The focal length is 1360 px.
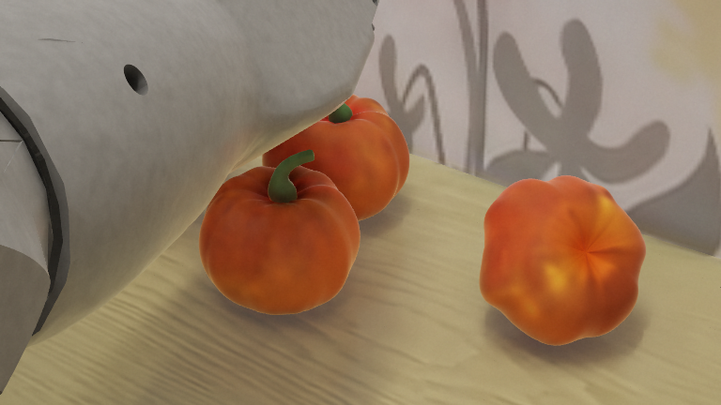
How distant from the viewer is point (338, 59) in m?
0.556

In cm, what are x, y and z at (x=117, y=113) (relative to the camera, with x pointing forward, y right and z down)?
(38.2, -6.8, -2.5)

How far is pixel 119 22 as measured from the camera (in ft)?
1.355

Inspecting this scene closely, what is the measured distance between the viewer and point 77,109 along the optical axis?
0.369m

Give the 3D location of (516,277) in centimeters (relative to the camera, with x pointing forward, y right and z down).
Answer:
(65.0, 7.5, 3.6)

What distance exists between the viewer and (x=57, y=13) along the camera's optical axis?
39.3 cm

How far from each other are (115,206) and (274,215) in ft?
0.967

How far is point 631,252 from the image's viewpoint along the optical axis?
2.168ft

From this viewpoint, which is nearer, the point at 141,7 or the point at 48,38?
the point at 48,38

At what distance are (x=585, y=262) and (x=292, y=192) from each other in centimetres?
15.0

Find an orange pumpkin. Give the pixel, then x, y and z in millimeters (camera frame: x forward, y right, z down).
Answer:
[274,256], at (666, -42, 26)

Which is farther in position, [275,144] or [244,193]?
[244,193]

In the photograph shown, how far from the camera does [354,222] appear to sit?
2.296 feet

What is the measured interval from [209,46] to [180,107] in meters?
0.045

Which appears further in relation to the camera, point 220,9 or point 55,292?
point 220,9

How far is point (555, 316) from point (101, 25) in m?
0.319

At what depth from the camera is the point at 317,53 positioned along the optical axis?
1.778 ft

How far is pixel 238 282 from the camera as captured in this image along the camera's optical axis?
67.8cm
